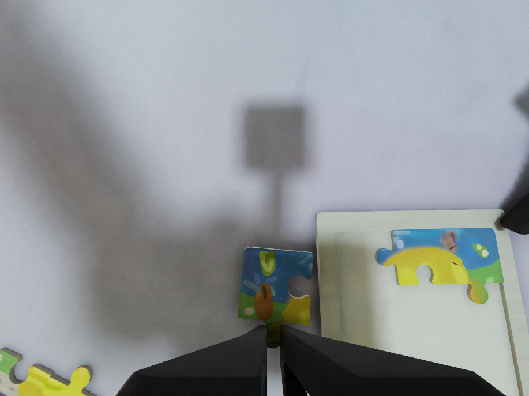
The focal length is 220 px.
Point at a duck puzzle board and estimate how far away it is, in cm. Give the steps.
Location: (483, 343)
Edges: (320, 307), (522, 304)
Span in pixels = √((522 - 320)² + (307 - 304)²) = 202 px
Actual span ≈ 10.7 cm
Distance = focal length · actual span / span in pixels = 220 · 10.7 / 202 = 11.7 cm
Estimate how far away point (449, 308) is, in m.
0.117
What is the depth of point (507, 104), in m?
0.138
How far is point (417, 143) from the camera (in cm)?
13.4
